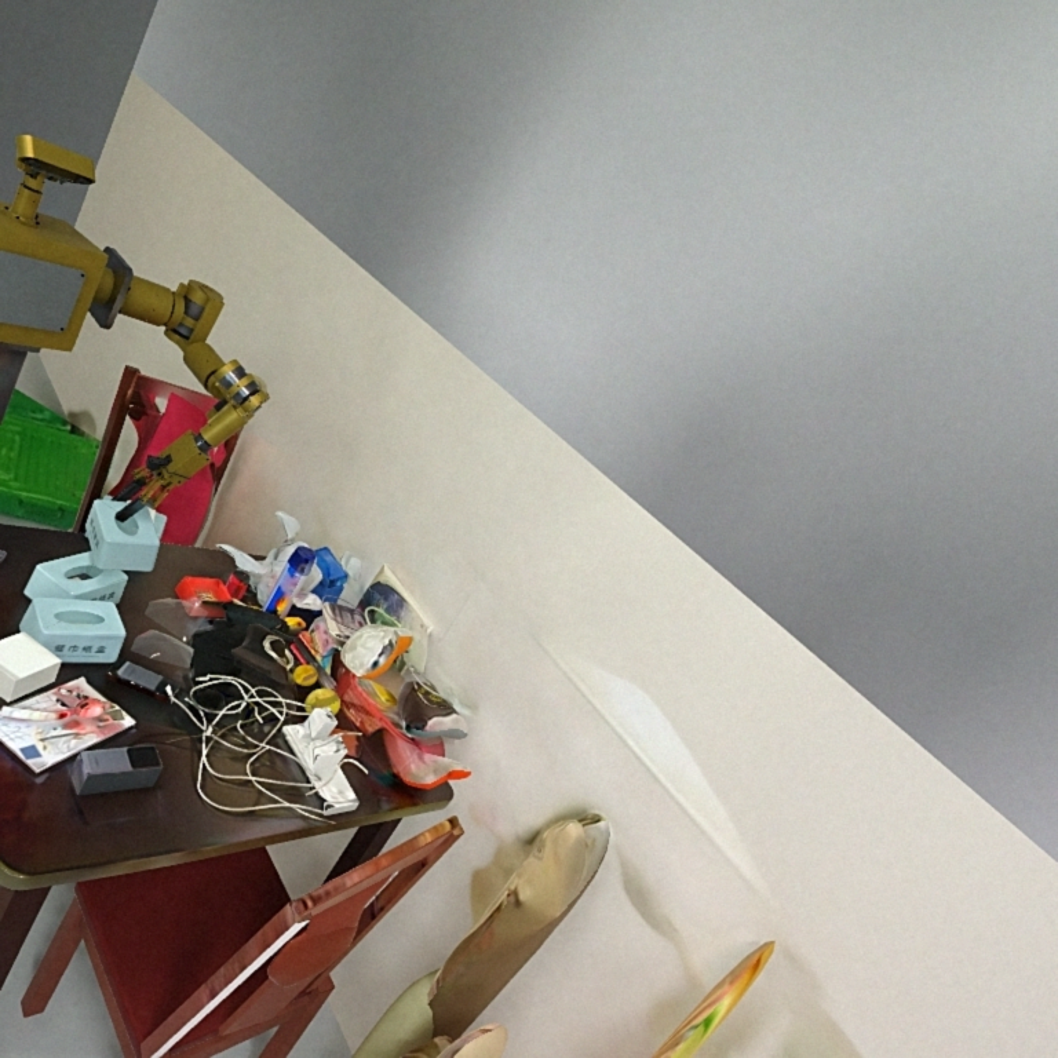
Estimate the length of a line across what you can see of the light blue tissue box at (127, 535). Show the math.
True span ≈ 15.1 cm
Edge pixels: (87, 533), (158, 537)
Span in pixels = sqrt((158 - 87)^2 + (537 - 533)^2) = 71 px
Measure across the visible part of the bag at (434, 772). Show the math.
True span ≈ 12.5 cm
Edge pixels: (405, 766), (460, 779)
Span in pixels = sqrt((460 - 405)^2 + (779 - 766)^2) = 57 px
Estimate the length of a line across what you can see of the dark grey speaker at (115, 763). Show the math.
True span ≈ 7.2 cm
Edge pixels: (114, 748), (118, 790)
Span in pixels = sqrt((118 - 114)^2 + (790 - 748)^2) = 42 px
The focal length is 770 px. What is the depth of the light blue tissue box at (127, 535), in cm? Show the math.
Depth = focal length * true span / span in pixels = 770 * 15.1 / 71 = 163.8 cm
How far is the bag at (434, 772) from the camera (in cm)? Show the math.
Depth = focal length * true span / span in pixels = 770 * 12.5 / 57 = 168.9 cm
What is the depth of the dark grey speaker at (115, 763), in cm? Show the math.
Depth = focal length * true span / span in pixels = 770 * 7.2 / 42 = 132.0 cm
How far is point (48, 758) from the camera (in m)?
1.30
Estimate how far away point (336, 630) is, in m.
1.89
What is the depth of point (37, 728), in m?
1.34
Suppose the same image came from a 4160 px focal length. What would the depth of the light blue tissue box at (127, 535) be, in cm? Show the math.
Depth = focal length * true span / span in pixels = 4160 * 15.1 / 71 = 884.7 cm
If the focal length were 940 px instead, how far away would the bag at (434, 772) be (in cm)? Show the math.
Depth = focal length * true span / span in pixels = 940 * 12.5 / 57 = 206.1 cm
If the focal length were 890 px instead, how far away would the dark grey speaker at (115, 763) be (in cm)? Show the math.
Depth = focal length * true span / span in pixels = 890 * 7.2 / 42 = 152.6 cm
